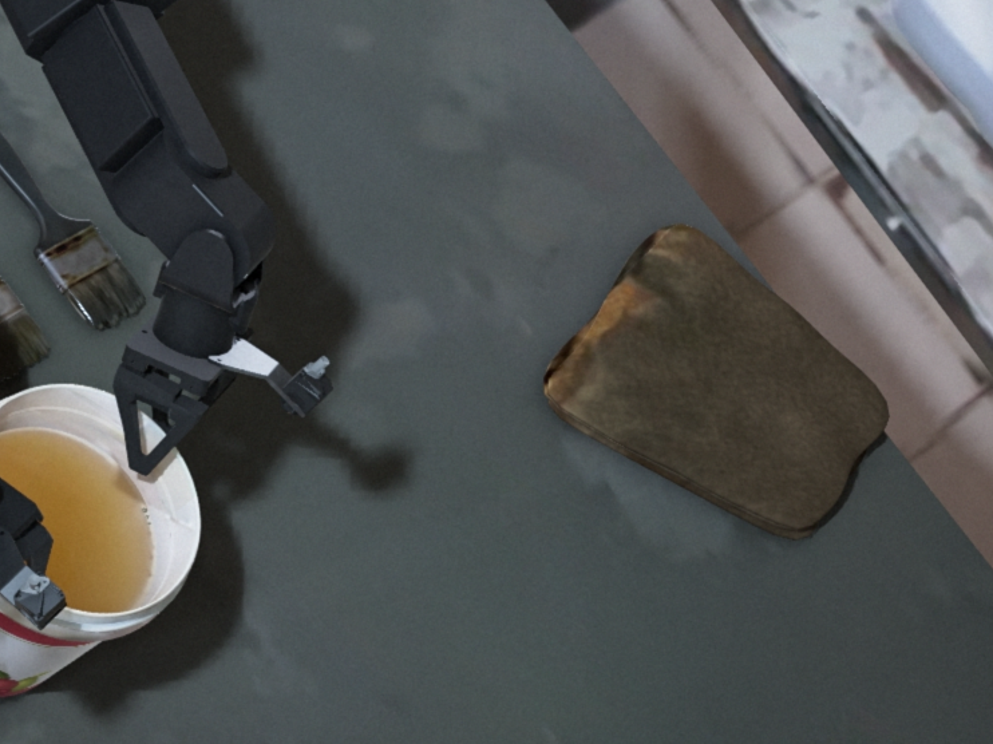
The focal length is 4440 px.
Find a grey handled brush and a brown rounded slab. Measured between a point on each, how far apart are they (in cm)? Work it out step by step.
Grey handled brush: at (83, 284), depth ≈ 339.0 cm
Brown rounded slab: at (782, 430), depth ≈ 367.1 cm
Difference across the image ≈ 55.6 cm
Depth difference = 367.1 − 339.0 = 28.1 cm
Total distance = √(difference across the image² + depth difference²) = √(55.6² + 28.1²) = 62.3 cm
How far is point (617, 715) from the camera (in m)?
3.477
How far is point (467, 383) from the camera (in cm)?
355.4
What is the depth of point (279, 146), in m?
3.567
